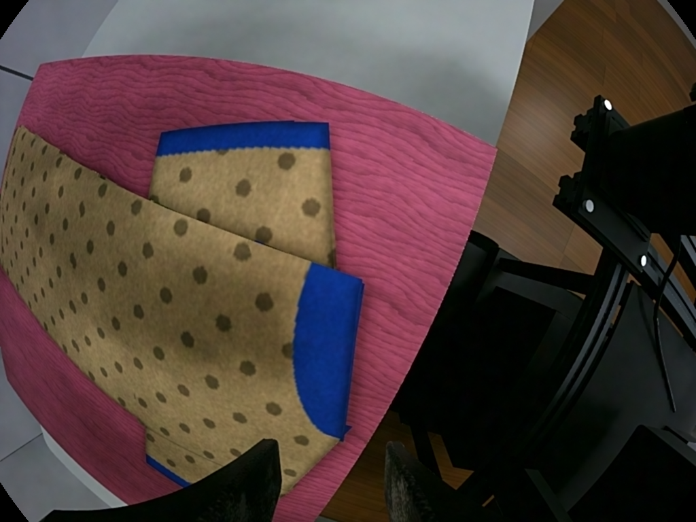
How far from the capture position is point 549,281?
46.6 cm

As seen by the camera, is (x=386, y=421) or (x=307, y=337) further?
(x=386, y=421)

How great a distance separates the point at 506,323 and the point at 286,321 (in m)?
0.631

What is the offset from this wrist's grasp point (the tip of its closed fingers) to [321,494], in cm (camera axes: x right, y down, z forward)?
(-1.4, 9.8, 7.4)

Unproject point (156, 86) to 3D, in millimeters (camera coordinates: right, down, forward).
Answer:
(-120, -110, 126)

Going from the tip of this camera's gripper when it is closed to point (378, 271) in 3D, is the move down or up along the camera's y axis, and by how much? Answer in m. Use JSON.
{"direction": "up", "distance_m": 0.057}

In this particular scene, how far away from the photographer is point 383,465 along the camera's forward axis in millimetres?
1057

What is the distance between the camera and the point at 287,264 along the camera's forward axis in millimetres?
120

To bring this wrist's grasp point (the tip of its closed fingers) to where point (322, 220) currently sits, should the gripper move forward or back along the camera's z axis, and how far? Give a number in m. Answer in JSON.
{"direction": "forward", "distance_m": 0.052}

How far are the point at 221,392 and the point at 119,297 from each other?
8.1cm

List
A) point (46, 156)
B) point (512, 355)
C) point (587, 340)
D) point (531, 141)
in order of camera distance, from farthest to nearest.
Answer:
point (531, 141) > point (512, 355) > point (587, 340) > point (46, 156)

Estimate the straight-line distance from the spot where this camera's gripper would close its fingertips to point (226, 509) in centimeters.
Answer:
4.5

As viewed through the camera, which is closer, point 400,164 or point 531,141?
point 400,164

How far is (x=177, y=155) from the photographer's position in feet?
0.412

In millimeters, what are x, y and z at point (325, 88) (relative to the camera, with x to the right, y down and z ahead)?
(-11, -86, 124)

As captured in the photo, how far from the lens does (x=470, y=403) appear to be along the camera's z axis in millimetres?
568

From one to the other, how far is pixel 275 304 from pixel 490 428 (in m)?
0.581

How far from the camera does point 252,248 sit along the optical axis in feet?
0.395

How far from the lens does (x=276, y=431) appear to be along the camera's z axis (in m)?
0.131

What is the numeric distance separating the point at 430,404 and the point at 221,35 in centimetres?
92.7

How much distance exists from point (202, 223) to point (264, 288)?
0.043 m

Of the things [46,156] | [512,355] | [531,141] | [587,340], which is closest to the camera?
[46,156]

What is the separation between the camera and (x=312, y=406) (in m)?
0.126

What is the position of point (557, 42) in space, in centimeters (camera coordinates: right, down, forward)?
(102.8, -107.5, 82.6)

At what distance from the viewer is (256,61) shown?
21.6 centimetres

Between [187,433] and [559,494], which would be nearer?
[187,433]

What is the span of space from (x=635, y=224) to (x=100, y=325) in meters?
0.411
